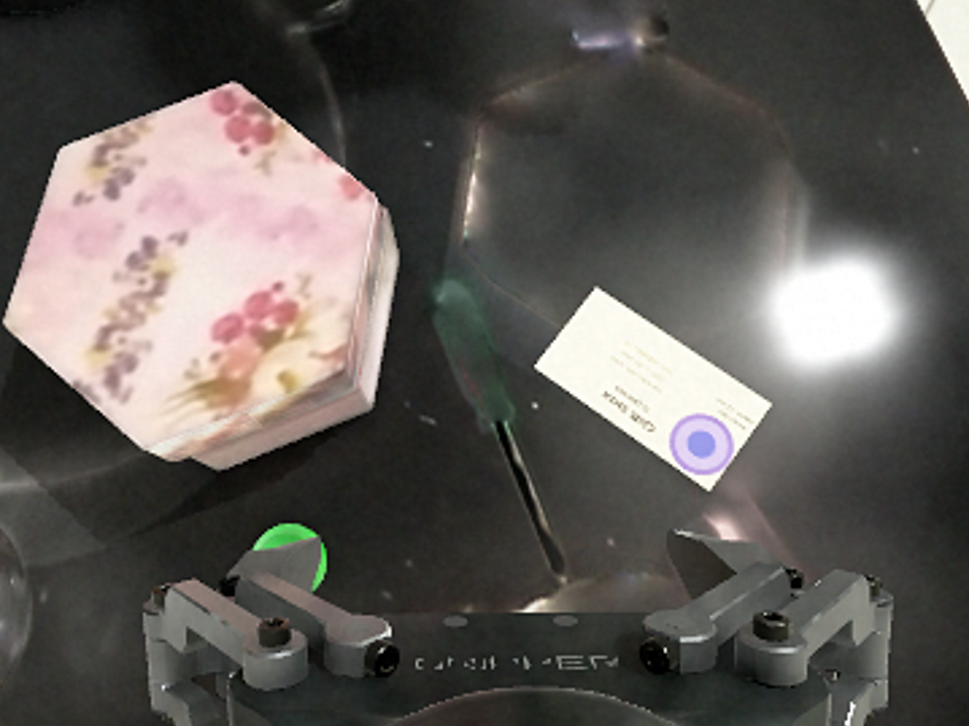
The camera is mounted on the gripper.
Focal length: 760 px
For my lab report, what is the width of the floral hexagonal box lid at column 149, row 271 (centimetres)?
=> 15.6 centimetres
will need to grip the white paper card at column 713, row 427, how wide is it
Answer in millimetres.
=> 47 millimetres
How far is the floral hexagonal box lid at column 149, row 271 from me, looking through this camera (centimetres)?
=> 29.4 centimetres
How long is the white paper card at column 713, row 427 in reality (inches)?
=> 3.6 inches
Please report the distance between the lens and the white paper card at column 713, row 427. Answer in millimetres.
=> 331 millimetres
